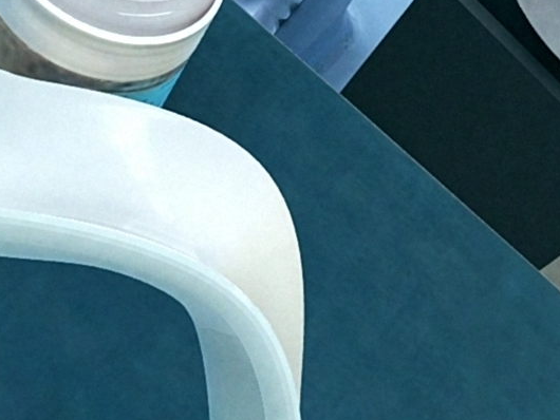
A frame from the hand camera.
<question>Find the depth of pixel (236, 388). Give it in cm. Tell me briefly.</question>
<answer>9.2 centimetres, roughly.</answer>
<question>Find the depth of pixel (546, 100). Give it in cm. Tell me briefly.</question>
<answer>49.3 centimetres, roughly.</answer>
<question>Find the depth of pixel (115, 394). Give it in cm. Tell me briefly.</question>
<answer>33.2 centimetres, roughly.</answer>
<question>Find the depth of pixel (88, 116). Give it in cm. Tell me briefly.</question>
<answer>9.9 centimetres, roughly.</answer>
